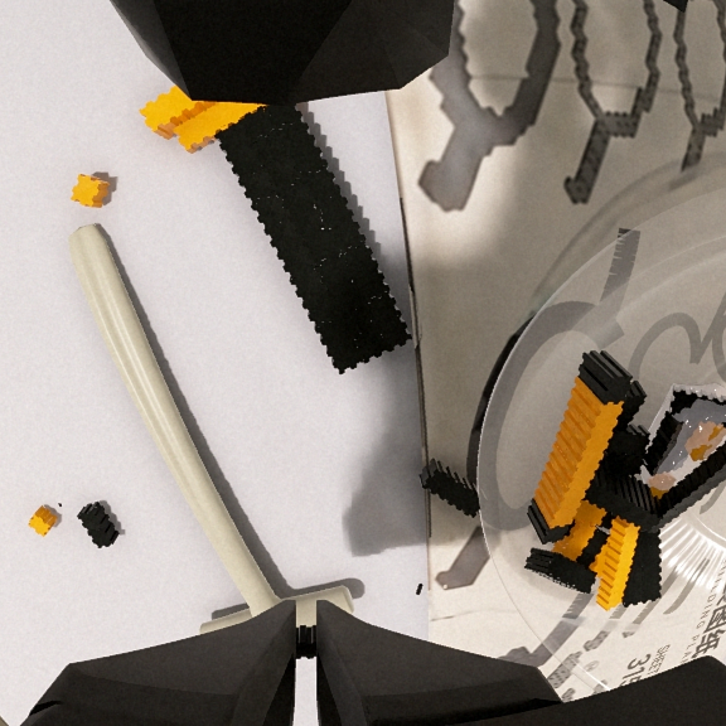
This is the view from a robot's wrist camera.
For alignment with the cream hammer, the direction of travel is left.
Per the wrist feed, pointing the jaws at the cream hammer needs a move up.
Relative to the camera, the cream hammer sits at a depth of 11 centimetres.
